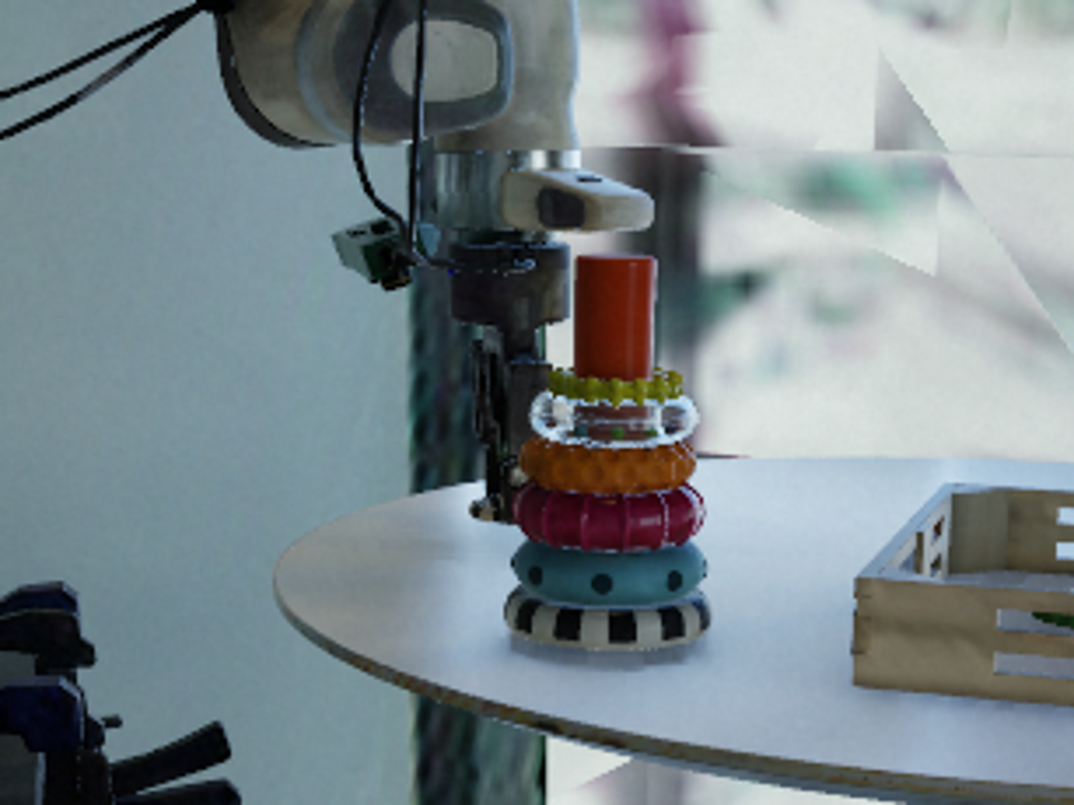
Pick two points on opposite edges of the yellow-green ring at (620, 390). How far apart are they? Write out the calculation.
True size ≈ 6.3 cm
Edges: (550, 385), (677, 385)
Apparent size = 677 - 550 = 127 px
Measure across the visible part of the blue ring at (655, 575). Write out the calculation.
True size ≈ 9.5 cm
Edges: (515, 572), (705, 572)
Apparent size = 705 - 515 = 190 px
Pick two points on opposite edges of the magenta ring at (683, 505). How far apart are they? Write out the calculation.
True size ≈ 9.3 cm
Edges: (514, 515), (702, 519)
Apparent size = sqrt((702 - 514)^2 + (519 - 515)^2) = 188 px
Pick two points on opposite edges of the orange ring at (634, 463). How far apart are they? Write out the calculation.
True size ≈ 8.8 cm
Edges: (518, 461), (695, 470)
Apparent size = sqrt((695 - 518)^2 + (470 - 461)^2) = 177 px
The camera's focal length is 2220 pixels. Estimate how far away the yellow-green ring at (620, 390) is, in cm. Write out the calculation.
Distance = focal length * true size / apparent size = 2220 * 6.3 / 127 = 110.1 cm
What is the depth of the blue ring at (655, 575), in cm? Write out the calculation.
Distance = focal length * true size / apparent size = 2220 * 9.5 / 190 = 111.0 cm
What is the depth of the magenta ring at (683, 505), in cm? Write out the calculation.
Distance = focal length * true size / apparent size = 2220 * 9.3 / 188 = 109.8 cm
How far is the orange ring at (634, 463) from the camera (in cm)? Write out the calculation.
Distance = focal length * true size / apparent size = 2220 * 8.8 / 177 = 110.4 cm
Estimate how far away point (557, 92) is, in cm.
132.4
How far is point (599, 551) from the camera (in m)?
1.091
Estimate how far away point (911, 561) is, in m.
1.183
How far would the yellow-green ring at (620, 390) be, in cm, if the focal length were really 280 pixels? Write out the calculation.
Distance = focal length * true size / apparent size = 280 * 6.3 / 127 = 13.9 cm
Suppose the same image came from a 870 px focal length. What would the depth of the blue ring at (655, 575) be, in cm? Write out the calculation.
Distance = focal length * true size / apparent size = 870 * 9.5 / 190 = 43.5 cm
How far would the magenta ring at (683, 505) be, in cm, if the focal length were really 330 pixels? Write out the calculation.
Distance = focal length * true size / apparent size = 330 * 9.3 / 188 = 16.3 cm
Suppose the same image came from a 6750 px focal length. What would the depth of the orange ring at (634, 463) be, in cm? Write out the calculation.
Distance = focal length * true size / apparent size = 6750 * 8.8 / 177 = 335.6 cm
